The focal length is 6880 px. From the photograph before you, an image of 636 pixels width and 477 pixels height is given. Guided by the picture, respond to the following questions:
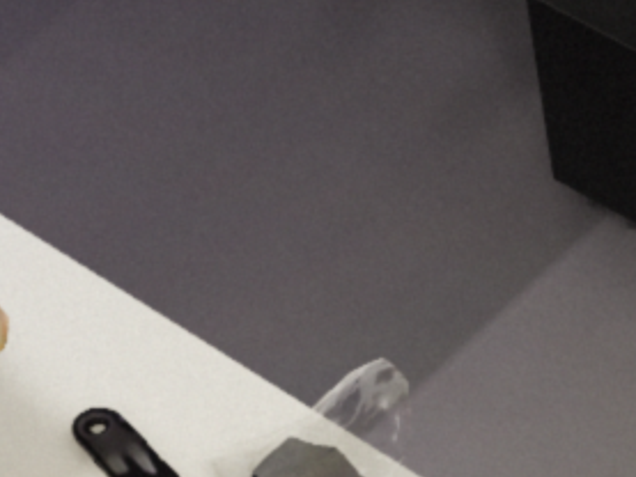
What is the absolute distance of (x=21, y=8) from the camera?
18.351 ft

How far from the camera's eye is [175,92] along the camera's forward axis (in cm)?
550.8

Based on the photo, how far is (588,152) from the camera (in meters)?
5.271

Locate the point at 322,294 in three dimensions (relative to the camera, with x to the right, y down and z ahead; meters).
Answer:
(0.004, 0.044, 5.343)

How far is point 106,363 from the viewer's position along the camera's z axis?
14.186ft

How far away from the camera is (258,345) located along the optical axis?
17.443ft

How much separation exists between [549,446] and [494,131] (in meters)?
0.331

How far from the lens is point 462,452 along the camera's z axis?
205.41 inches

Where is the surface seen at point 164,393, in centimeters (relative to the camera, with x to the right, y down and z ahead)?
(-9.6, 9.7, 430.1)

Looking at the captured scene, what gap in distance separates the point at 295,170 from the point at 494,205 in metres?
0.167

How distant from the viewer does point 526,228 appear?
17.593 ft

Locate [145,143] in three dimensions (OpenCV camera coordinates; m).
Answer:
(-0.137, -0.076, 5.475)

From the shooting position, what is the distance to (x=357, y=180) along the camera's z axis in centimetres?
541.9

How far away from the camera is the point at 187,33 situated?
5550mm
